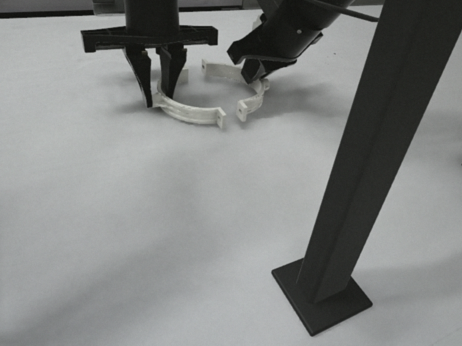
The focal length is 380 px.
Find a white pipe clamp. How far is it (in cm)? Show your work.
Position in the image: (197, 114)
Opposite edges: (156, 92), (225, 127)
Apparent span = √((225 - 156)² + (127 - 92)²) = 77 px
Real span ≈ 10.0 cm
Distance from the camera = focal length · real span / apparent span = 380 · 10.0 / 77 = 49.4 cm
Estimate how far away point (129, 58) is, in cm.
42.1
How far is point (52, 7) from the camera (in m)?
0.698
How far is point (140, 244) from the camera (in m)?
0.323
